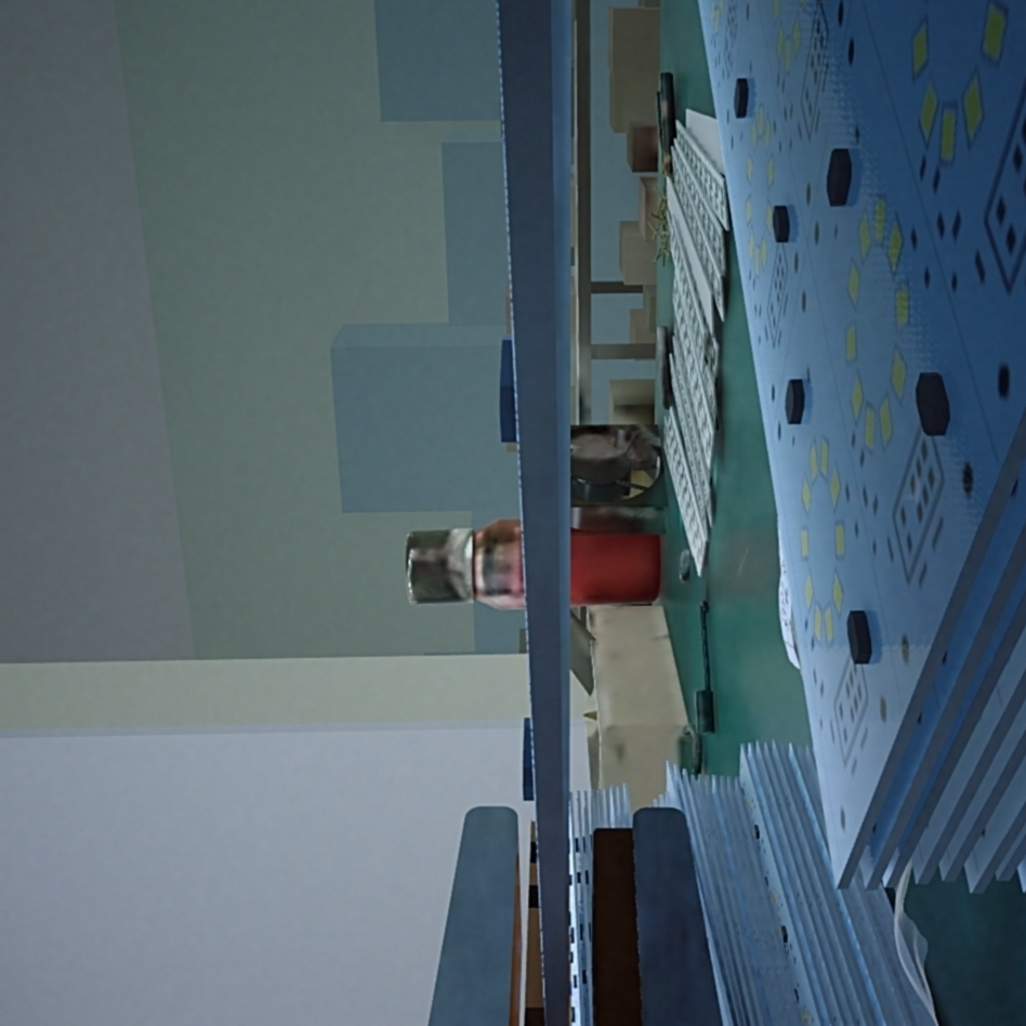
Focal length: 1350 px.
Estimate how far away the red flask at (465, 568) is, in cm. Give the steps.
Physical size ≈ 7.3 cm
Edges: (465, 528), (465, 602)
Size in the image = 602 − 528 = 74 px
Depth = focal length × physical size / size in the image = 1350 × 7.3 / 74 = 133.2 cm
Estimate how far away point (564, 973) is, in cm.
7.7
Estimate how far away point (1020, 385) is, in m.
0.084
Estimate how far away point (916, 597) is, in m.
0.109
